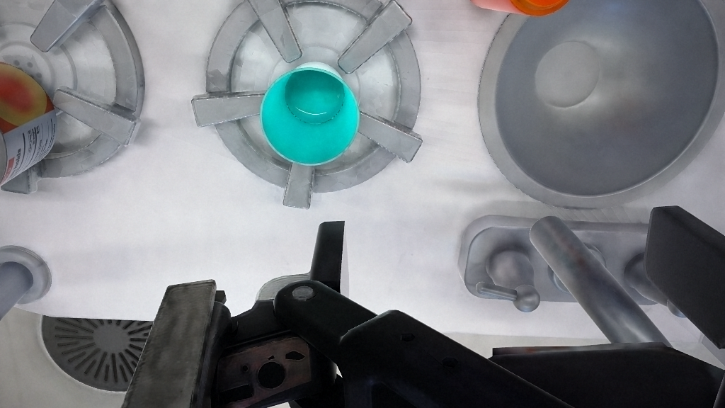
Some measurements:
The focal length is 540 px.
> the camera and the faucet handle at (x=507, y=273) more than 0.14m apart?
yes
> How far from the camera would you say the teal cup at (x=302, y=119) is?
around 0.329m
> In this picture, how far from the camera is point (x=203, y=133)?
around 0.347m
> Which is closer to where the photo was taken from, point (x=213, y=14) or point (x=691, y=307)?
point (x=691, y=307)
